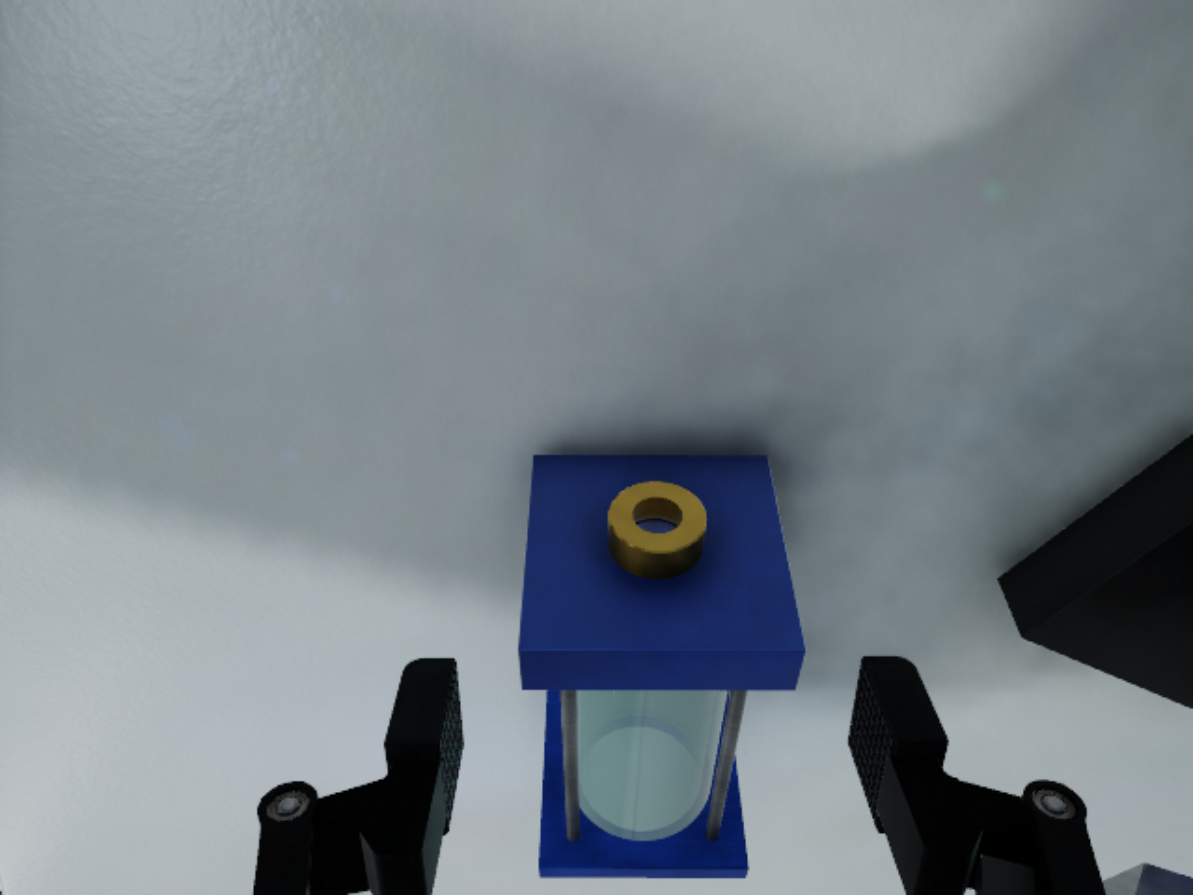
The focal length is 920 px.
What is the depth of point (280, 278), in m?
0.15
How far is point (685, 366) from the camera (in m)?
0.17
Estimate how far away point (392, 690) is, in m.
0.24
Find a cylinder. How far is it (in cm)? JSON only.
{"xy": [632, 625], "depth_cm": 15.0}
